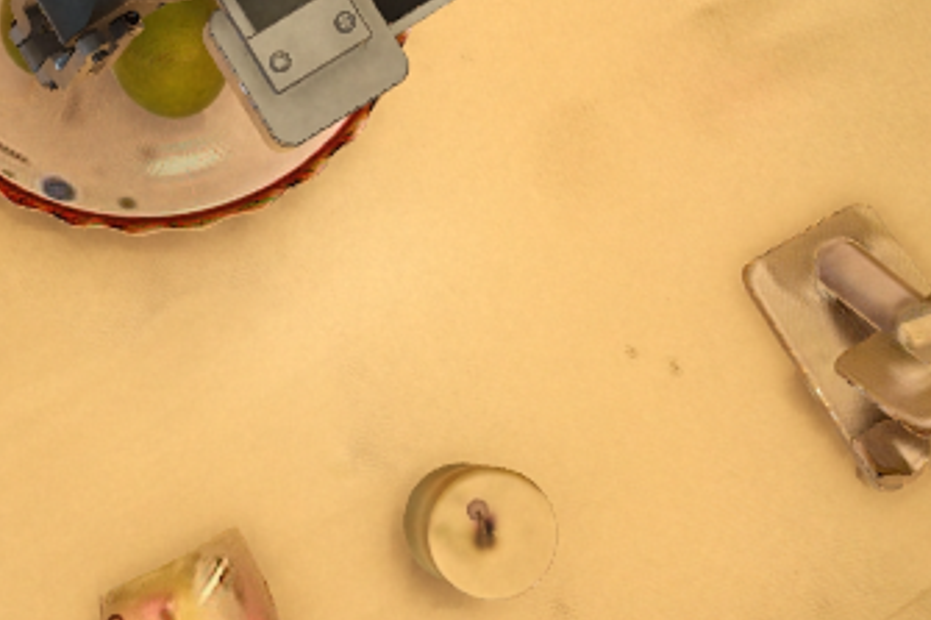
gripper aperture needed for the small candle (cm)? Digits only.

4.8

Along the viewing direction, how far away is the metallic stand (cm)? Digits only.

77.1

